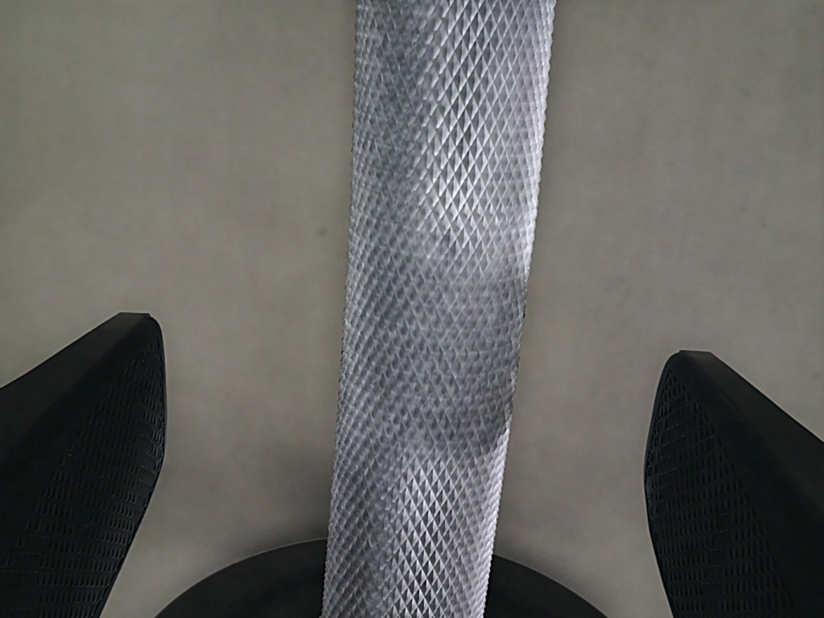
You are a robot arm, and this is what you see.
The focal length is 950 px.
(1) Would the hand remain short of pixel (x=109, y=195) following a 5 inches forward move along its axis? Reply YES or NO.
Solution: NO
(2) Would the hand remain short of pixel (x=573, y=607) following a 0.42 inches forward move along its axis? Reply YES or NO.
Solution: YES
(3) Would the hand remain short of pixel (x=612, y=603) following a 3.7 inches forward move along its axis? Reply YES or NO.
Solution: NO
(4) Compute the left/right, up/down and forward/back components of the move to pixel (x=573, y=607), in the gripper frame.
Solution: right: 1.2 inches, down: 2.5 inches, forward: 1.0 inches
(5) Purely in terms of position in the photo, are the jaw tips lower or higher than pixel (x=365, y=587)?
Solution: higher
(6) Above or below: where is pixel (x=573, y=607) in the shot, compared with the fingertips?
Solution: below
